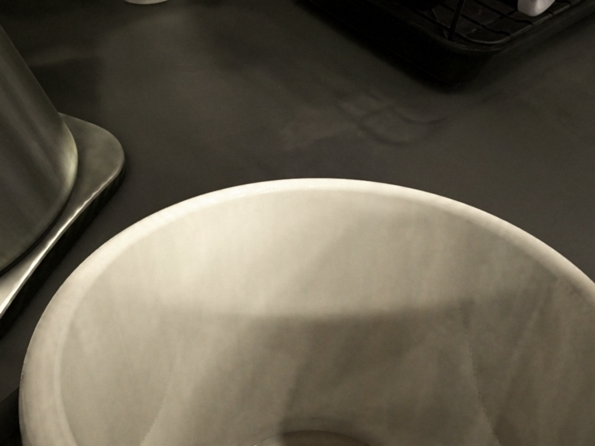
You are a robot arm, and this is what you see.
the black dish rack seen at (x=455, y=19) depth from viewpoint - 26.6 centimeters
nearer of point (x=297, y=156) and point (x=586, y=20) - point (x=297, y=156)
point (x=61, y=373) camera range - 5.1 centimeters
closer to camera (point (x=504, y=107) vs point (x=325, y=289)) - point (x=325, y=289)
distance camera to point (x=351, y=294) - 11.4 centimeters
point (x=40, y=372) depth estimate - 4.8 centimeters
